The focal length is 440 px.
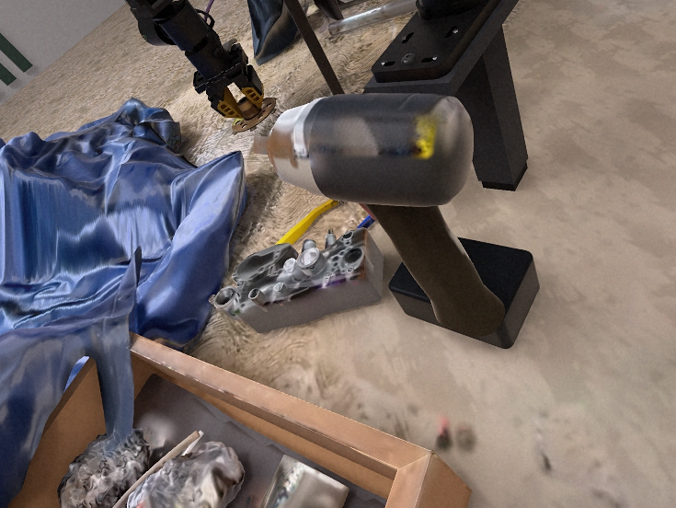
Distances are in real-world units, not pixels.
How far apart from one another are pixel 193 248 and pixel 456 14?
450mm

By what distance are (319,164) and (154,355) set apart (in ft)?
0.92

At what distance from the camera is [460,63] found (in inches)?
12.83

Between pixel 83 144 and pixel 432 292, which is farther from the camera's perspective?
pixel 83 144

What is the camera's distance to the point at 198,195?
0.71m

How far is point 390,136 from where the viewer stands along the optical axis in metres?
0.24

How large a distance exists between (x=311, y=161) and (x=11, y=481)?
16.52 inches

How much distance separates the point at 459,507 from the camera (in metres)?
0.31

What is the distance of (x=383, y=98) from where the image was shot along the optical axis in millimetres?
257

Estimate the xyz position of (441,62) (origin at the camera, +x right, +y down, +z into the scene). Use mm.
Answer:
(75, -138, 319)

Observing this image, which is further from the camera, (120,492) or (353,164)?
(120,492)

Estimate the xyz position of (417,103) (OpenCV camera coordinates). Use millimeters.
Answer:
(43, -82, 242)

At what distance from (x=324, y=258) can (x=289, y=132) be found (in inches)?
8.33

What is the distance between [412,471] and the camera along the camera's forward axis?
0.861 feet

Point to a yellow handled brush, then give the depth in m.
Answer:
(300,231), 0.611 m

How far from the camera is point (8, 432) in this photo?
421mm

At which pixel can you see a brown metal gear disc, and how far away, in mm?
(252,115), 795 mm

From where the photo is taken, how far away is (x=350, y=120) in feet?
0.84
